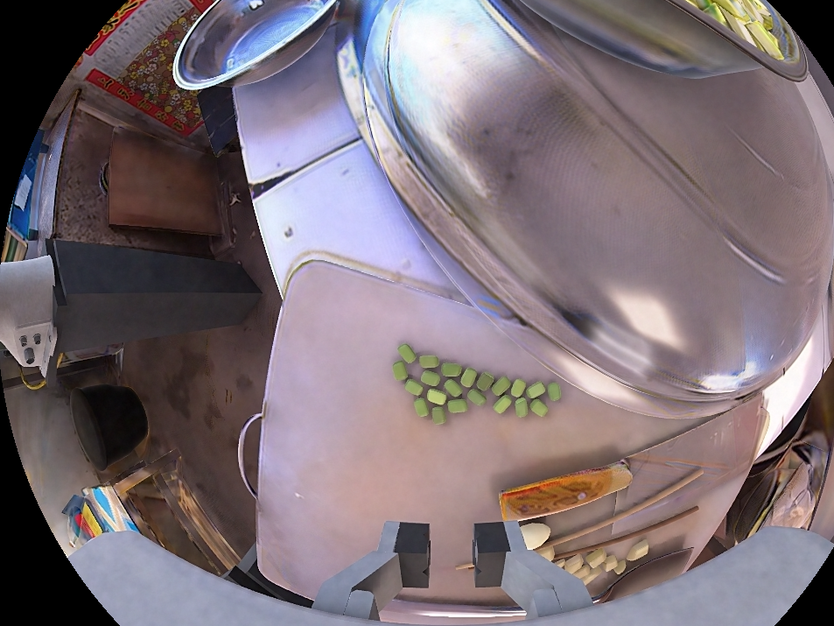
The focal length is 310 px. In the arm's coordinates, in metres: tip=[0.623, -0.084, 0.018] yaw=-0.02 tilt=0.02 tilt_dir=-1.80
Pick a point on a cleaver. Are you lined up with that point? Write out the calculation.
Cleaver: pixel (670, 463)
Spot straight below the gripper: (450, 421)
Offset right in the picture: about 0.188 m
Offset up in the picture: about -0.055 m
Picture right, in the arm's axes = (cos(yaw), sin(yaw)) = (cos(-0.02), sin(-0.02)) = (1.000, -0.020)
Picture up, in the arm's axes = (-sin(yaw), cos(yaw)) = (0.020, 1.000)
Move = offset right * picture right + offset up * picture up = 0.188 * (1.000, -0.020) + (-0.055) * (0.020, 1.000) = (0.187, -0.059) m
Goal = tip + move = (0.623, -0.084) + (0.187, -0.059) = (0.810, -0.143) m
Distance to move = sqrt(0.187^2 + (-0.059)^2) = 0.196 m
Lined up (within 0.02 m)? 0.196 >= 0.02, so no
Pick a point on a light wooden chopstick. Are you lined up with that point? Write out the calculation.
Light wooden chopstick: pixel (689, 478)
Spot straight below the gripper: (450, 421)
Offset right in the picture: about 0.215 m
Offset up in the picture: about -0.075 m
Picture right, in the arm's axes = (cos(yaw), sin(yaw)) = (cos(-0.02), sin(-0.02)) = (1.000, -0.020)
Picture up, in the arm's axes = (-sin(yaw), cos(yaw)) = (0.020, 1.000)
Move = offset right * picture right + offset up * picture up = 0.215 * (1.000, -0.020) + (-0.075) * (0.020, 1.000) = (0.213, -0.079) m
Goal = tip + move = (0.623, -0.084) + (0.213, -0.079) = (0.836, -0.163) m
Distance to move = sqrt(0.213^2 + (-0.079)^2) = 0.227 m
Lined up (within 0.02 m)? 0.227 >= 0.02, so no
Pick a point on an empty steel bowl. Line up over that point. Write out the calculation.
Empty steel bowl: pixel (259, 45)
Spot straight below the gripper: (450, 421)
Offset right in the picture: about -0.195 m
Offset up in the picture: about 0.347 m
Picture right, in the arm's axes = (cos(yaw), sin(yaw)) = (cos(-0.02), sin(-0.02)) = (1.000, -0.020)
Picture up, in the arm's axes = (-sin(yaw), cos(yaw)) = (0.020, 1.000)
Move = offset right * picture right + offset up * picture up = -0.195 * (1.000, -0.020) + 0.347 * (0.020, 1.000) = (-0.188, 0.351) m
Goal = tip + move = (0.623, -0.084) + (-0.188, 0.351) = (0.435, 0.267) m
Distance to move = sqrt((-0.188)^2 + 0.351^2) = 0.398 m
Lined up already (within 0.02 m)? 0.398 >= 0.02, so no
